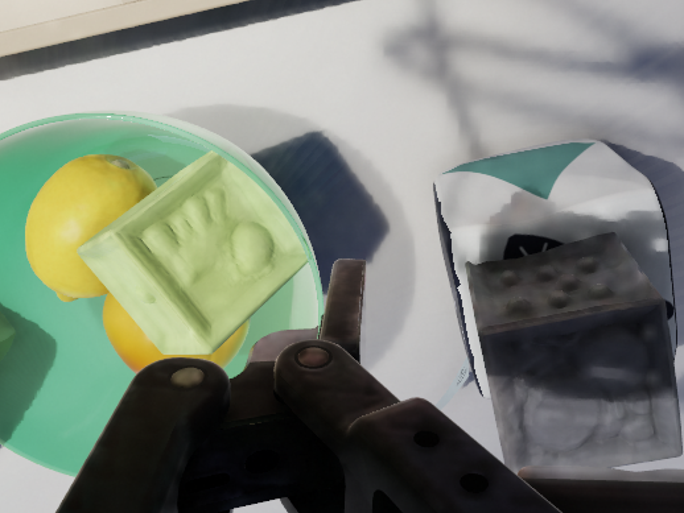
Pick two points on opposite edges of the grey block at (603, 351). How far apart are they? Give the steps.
Actual size ≈ 5.4 cm
Edge pixels: (486, 374), (670, 339)
Apparent size = sqrt((670 - 486)^2 + (374 - 339)^2) = 187 px
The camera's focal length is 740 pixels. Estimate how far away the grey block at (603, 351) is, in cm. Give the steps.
Distance from the camera = focal length * actual size / apparent size = 740 * 5.4 / 187 = 21.4 cm
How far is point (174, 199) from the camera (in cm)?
25.5
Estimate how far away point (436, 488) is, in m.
0.08
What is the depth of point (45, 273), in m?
0.30
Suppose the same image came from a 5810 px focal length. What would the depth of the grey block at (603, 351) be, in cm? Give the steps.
Distance from the camera = focal length * actual size / apparent size = 5810 * 5.4 / 187 = 167.8 cm
